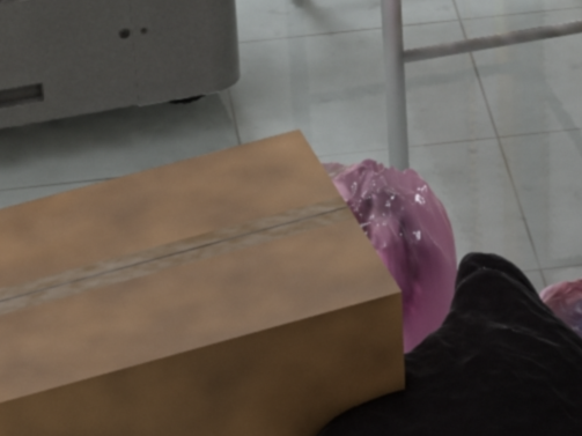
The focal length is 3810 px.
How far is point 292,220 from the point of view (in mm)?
4346

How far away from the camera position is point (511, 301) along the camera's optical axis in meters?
4.408

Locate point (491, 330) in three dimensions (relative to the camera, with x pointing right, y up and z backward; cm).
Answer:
(22.8, -12.8, -434.3)

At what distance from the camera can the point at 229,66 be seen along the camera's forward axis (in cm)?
512.8

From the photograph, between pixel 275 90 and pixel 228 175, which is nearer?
pixel 228 175

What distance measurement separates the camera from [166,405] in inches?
164.34

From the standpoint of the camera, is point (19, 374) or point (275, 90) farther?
point (275, 90)

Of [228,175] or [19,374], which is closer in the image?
[19,374]

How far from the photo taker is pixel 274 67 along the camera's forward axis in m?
5.309

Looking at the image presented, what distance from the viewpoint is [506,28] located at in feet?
17.616

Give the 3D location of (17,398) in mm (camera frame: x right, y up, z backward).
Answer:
(-294, -194, -4114)

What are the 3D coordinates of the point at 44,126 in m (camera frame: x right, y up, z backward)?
(-0.336, 0.125, -5.203)

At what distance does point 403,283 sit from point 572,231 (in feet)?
1.724

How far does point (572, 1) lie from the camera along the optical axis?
5426 mm

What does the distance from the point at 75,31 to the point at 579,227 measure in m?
0.716

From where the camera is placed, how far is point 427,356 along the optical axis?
4.315 meters

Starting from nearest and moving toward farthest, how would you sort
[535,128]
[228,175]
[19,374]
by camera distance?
[19,374] → [228,175] → [535,128]

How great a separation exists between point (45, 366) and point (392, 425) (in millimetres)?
387

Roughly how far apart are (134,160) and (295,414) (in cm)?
95.3

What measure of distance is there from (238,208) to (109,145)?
792mm

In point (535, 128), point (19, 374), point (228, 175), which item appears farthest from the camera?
point (535, 128)

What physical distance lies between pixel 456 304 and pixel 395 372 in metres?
0.207

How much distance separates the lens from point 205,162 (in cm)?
448.1
